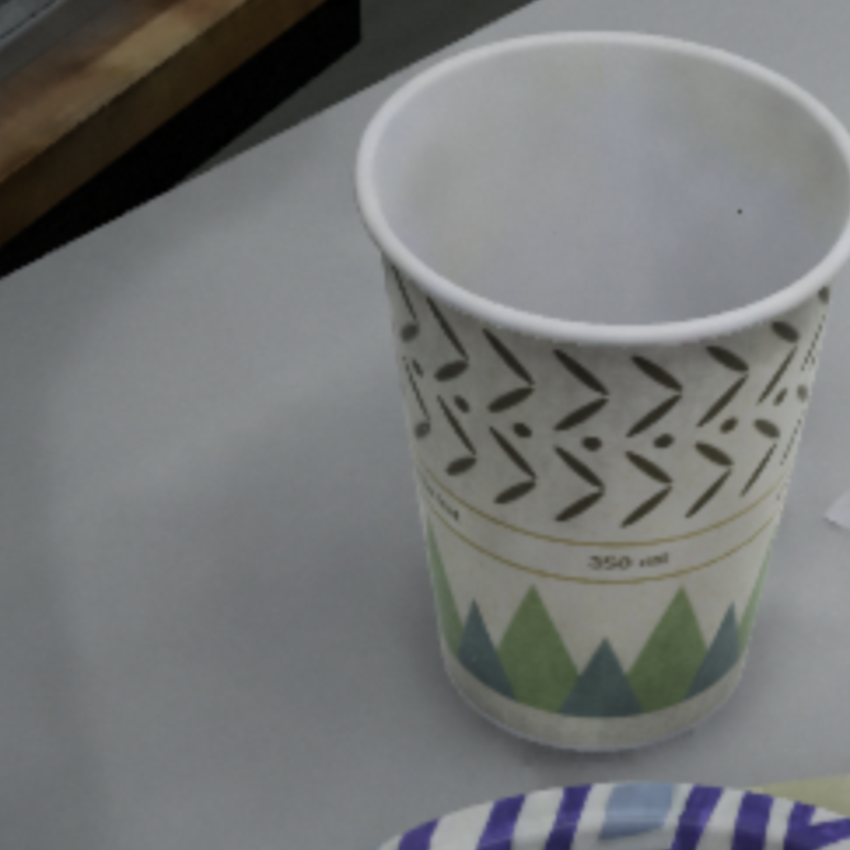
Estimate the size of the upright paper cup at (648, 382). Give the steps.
Actual span ≈ 13.0 cm
Edge pixels: (581, 32), (712, 713)
Span in the image = sqrt((712 - 581)^2 + (713 - 32)^2) = 693 px
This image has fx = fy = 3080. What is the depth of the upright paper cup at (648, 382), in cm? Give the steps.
Distance = focal length * actual span / span in the image = 3080 * 13.0 / 693 = 57.8 cm
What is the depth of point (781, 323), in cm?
51.8
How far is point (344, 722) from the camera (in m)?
0.586
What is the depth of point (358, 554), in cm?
62.1
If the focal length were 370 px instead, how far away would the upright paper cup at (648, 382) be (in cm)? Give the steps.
Distance = focal length * actual span / span in the image = 370 * 13.0 / 693 = 6.9 cm
